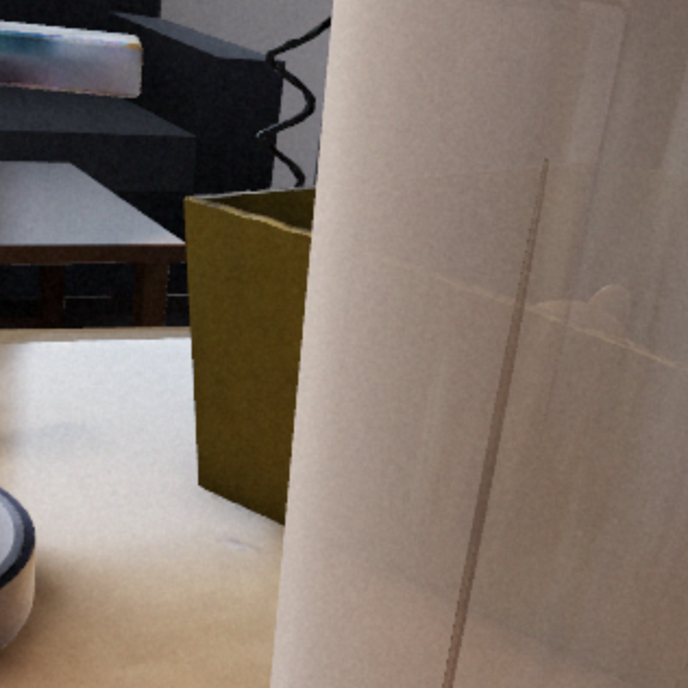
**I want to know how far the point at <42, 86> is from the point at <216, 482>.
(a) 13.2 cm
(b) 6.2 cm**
(a)

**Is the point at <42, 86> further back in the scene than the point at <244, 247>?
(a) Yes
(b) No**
(b)

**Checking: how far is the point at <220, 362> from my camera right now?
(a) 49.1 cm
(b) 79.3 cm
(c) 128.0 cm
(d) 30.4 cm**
(d)

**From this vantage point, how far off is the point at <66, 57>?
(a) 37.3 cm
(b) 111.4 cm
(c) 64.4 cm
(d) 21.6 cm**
(d)

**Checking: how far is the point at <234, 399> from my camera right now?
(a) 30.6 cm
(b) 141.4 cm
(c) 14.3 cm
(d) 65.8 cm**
(a)

